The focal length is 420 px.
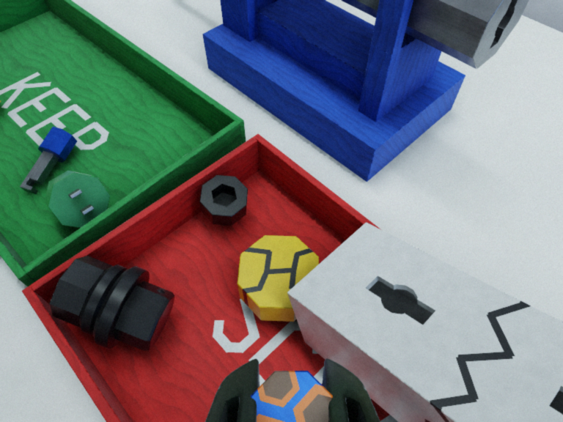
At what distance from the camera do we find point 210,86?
1.055 feet

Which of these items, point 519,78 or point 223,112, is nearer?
point 223,112

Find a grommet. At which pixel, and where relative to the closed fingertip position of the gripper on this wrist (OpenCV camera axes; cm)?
(228,195), offset (-3.2, -4.6, 14.7)

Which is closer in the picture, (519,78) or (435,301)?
(435,301)

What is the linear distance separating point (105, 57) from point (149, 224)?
0.184m

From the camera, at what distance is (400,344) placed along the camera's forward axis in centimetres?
15.1

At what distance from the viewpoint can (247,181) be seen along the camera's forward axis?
26.2cm

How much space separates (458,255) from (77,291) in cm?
19.6

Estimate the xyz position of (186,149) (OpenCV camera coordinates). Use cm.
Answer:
(-6.2, -4.1, 27.8)

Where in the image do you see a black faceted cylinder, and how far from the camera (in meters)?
[135, 311], 0.183 meters

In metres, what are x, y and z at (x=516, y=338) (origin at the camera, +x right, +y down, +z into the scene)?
(0.079, 0.043, 0.143)

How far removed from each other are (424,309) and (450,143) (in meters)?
0.136

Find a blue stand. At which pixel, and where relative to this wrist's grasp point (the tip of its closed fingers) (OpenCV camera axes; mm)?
(319, 56), offset (22, -136, 177)

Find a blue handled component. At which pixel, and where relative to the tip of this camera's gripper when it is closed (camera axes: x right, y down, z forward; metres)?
[59, 151], offset (-0.139, -0.074, 0.168)

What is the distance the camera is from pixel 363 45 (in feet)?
0.875

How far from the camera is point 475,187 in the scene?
26.6 cm

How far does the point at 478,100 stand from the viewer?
1.024 feet

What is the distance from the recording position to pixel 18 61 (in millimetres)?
331

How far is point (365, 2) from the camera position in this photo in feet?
0.725

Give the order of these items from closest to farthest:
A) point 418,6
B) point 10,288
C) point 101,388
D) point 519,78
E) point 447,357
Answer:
point 447,357 → point 101,388 → point 418,6 → point 10,288 → point 519,78

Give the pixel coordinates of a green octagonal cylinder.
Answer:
(76,191)

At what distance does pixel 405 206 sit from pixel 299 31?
0.132 meters
